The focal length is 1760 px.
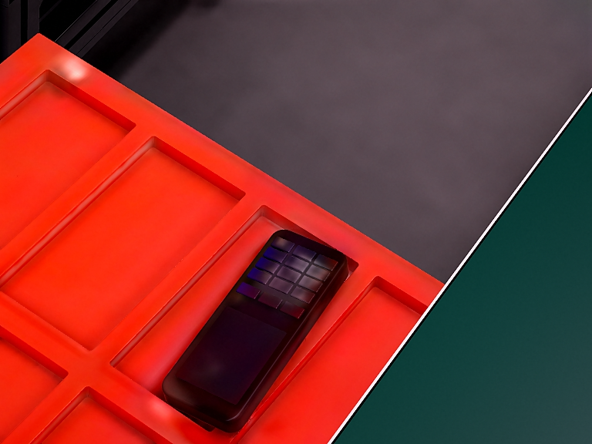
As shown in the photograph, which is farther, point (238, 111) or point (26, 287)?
point (238, 111)

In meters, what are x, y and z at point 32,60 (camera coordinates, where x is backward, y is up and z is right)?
(-1.069, 0.098, -0.160)

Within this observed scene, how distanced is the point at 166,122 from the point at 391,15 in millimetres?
790

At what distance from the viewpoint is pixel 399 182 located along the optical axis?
5.476 feet

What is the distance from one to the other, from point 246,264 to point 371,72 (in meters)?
0.772

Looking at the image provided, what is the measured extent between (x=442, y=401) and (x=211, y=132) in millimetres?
1099

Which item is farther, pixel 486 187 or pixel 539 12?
pixel 539 12

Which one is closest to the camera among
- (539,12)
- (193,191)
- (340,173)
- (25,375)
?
(25,375)

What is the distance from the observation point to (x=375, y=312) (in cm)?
99.8

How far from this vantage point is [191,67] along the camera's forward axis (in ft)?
5.665

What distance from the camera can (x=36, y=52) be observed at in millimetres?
1074

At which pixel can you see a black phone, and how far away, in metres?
(279, 322), 0.959 metres

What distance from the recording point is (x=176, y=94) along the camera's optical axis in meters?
1.702

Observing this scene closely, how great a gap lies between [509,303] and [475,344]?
0.023m

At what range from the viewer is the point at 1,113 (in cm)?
104.8

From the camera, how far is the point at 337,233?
101.6cm

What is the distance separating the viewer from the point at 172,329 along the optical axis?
3.194ft

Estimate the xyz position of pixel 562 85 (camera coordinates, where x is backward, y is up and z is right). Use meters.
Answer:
(-1.775, 0.137, 0.269)
